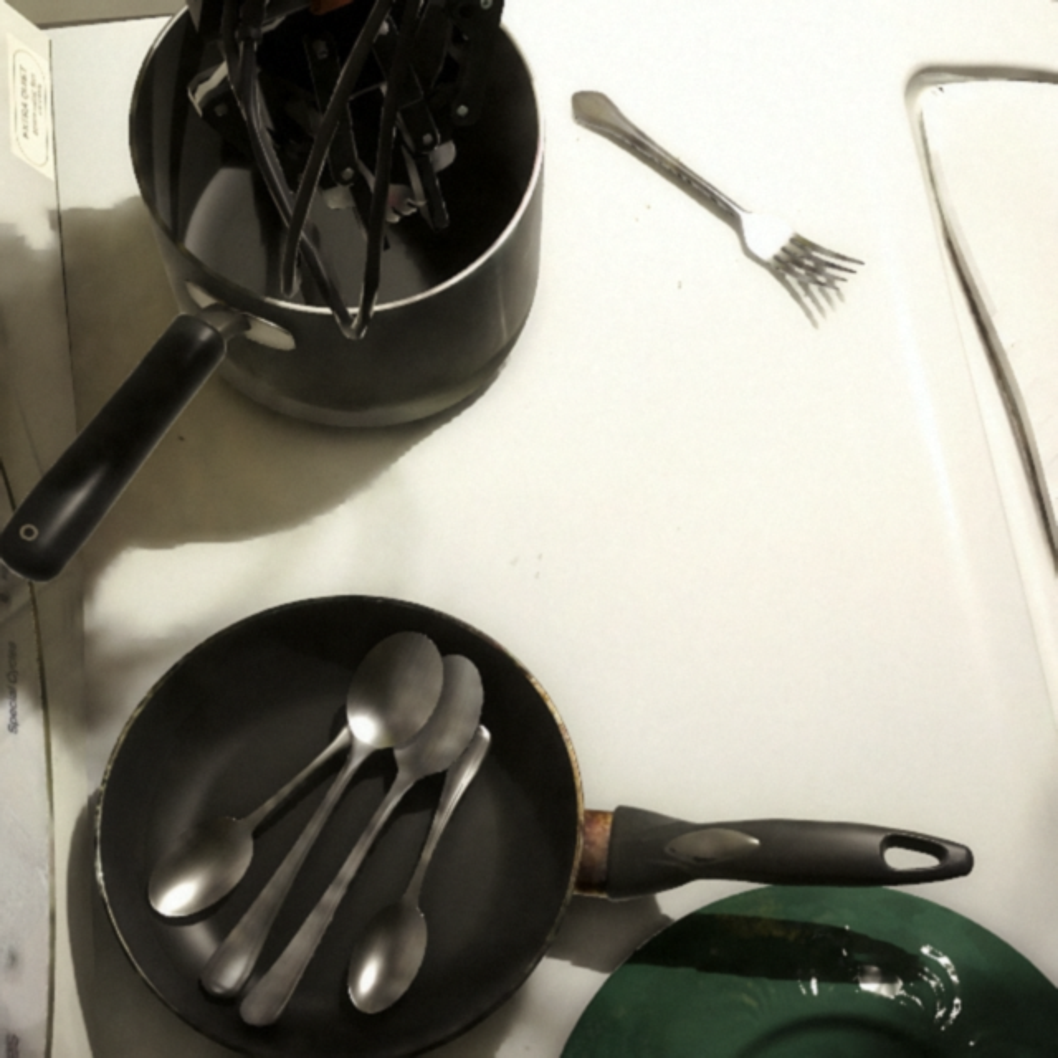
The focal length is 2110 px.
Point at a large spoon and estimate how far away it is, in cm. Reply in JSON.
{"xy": [462, 705], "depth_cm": 91.1}
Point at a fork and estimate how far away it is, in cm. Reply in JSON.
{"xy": [600, 113], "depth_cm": 105.8}
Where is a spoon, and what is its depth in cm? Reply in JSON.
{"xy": [374, 971], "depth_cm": 87.6}
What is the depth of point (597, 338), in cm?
101.0
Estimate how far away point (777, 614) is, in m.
0.950
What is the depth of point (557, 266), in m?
1.027
